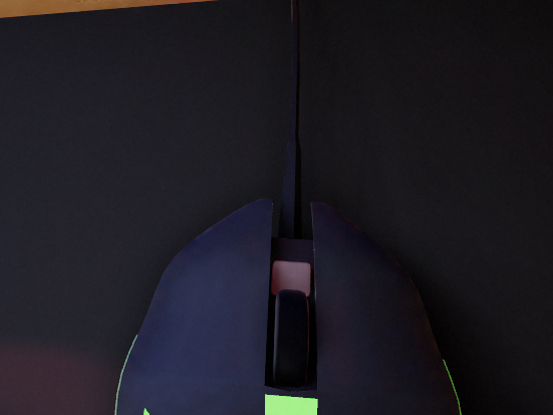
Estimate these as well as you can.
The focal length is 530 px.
How far is the mouse cord near x=293, y=182 from me, looking through this camera? 12.7 cm
How far does the point at x=84, y=307 lie from the point of view of this shot? 12.9 cm
Depth of the point at x=502, y=40 from the viewer? 15.9 cm
Estimate, in the real 3D scene, the distance from the mouse cord near x=293, y=182 to the point at x=488, y=45. 7.9 cm
